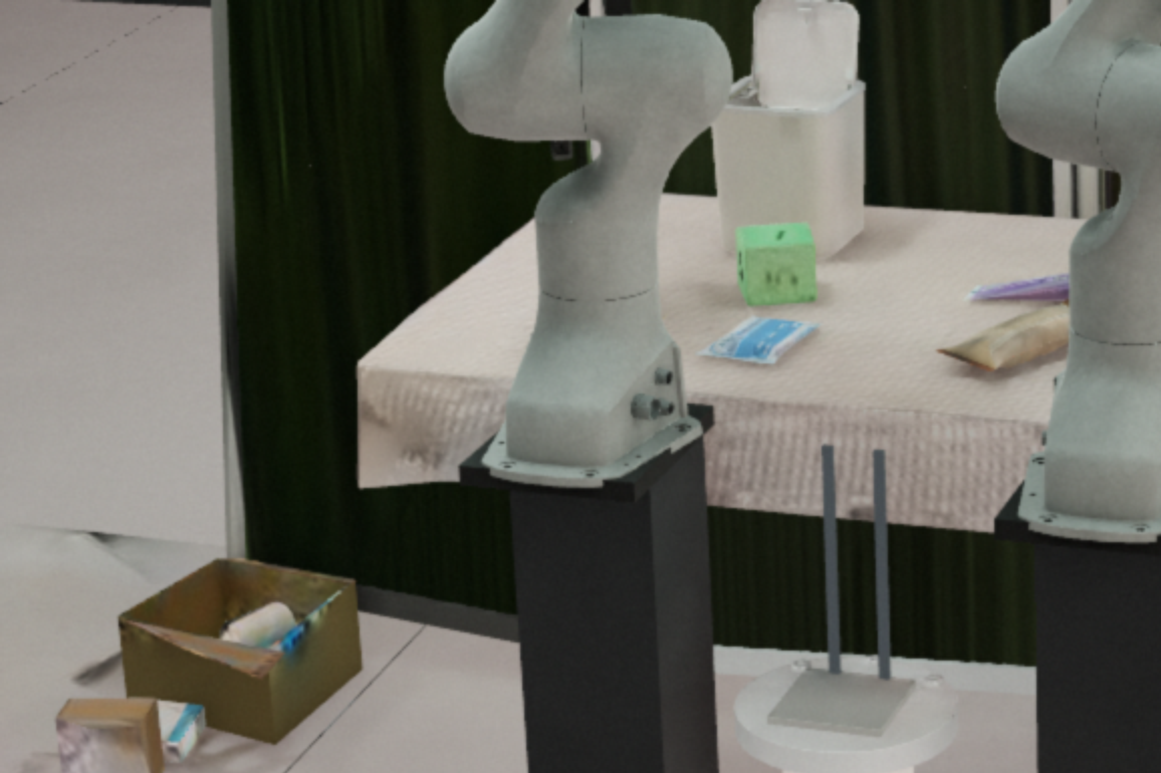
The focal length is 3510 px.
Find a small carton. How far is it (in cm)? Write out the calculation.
Position in the image: (109, 757)
Edge pixels: (58, 752), (162, 745)
Size in pixels = sqrt((162 - 58)^2 + (752 - 745)^2) = 104 px
Actual size: about 12.5 cm
Depth = focal length * actual size / size in pixels = 3510 * 12.5 / 104 = 421.9 cm
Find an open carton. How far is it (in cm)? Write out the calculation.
Position in the image: (242, 677)
Edge pixels: (118, 625), (361, 670)
Size in pixels = sqrt((361 - 118)^2 + (670 - 625)^2) = 247 px
Actual size: about 31.9 cm
Depth = focal length * actual size / size in pixels = 3510 * 31.9 / 247 = 453.3 cm
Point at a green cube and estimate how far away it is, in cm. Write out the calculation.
Position in the image: (770, 260)
Edge pixels: (737, 266), (815, 262)
Size in pixels = sqrt((815 - 737)^2 + (266 - 262)^2) = 78 px
Actual size: about 8.2 cm
Depth = focal length * actual size / size in pixels = 3510 * 8.2 / 78 = 369.0 cm
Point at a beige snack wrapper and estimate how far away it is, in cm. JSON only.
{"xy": [1021, 330], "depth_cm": 338.6}
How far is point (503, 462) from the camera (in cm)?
315.8
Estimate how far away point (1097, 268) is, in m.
2.971
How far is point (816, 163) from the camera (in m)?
3.680
